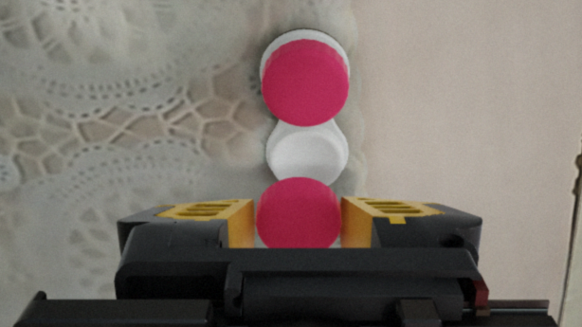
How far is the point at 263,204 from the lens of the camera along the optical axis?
20.4cm

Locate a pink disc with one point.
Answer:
(292, 220)

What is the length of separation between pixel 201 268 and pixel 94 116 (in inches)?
4.83

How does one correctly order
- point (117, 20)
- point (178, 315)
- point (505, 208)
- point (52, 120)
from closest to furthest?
1. point (178, 315)
2. point (117, 20)
3. point (52, 120)
4. point (505, 208)

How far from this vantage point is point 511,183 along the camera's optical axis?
242 millimetres

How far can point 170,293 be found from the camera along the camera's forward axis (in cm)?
12.9

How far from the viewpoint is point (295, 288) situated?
11.7 cm

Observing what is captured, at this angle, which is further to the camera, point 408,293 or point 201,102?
point 201,102

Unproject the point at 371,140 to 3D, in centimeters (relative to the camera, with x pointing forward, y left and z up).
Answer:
(23.3, -2.9, 0.8)

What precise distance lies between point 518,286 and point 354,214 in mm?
131

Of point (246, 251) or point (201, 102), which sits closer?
point (246, 251)

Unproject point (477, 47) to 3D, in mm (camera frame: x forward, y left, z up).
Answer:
(211, -62, 38)

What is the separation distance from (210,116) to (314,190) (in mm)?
50

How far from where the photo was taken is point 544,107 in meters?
0.223

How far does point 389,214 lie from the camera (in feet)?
0.500

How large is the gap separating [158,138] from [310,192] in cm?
6.6

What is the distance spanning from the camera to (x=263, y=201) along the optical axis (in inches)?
8.08

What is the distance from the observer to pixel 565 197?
0.806 feet
